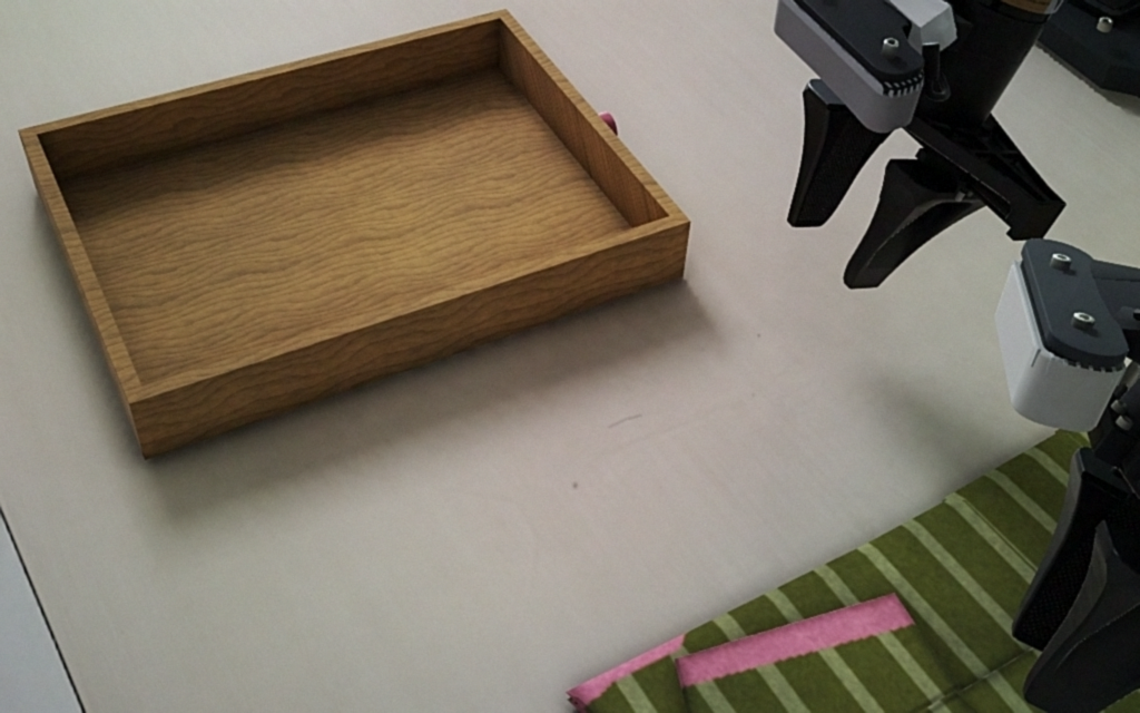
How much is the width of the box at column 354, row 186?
Roughly 296 millimeters
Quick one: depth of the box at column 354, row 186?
Roughly 762 millimeters
